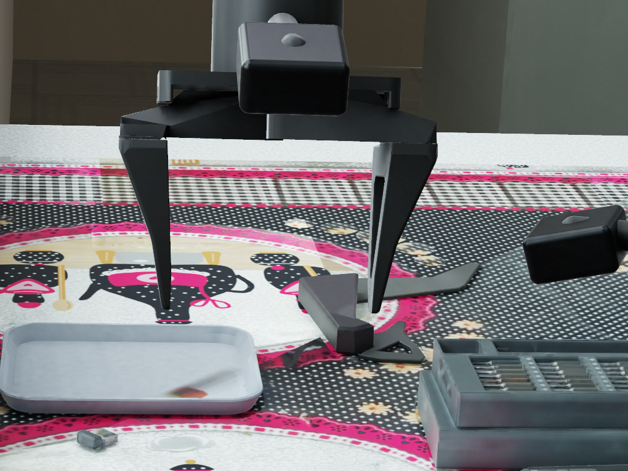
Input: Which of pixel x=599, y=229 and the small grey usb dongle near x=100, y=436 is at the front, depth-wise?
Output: pixel x=599, y=229
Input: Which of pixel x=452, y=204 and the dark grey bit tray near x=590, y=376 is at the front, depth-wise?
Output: the dark grey bit tray near x=590, y=376
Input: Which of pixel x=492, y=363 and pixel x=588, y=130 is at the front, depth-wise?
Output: pixel x=492, y=363
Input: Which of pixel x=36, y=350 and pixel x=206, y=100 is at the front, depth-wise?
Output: pixel x=206, y=100
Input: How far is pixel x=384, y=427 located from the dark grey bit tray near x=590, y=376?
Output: 12.1 cm
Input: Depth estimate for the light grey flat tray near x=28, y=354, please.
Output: 126.3 cm
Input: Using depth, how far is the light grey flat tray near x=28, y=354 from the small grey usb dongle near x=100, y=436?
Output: 14.2 cm
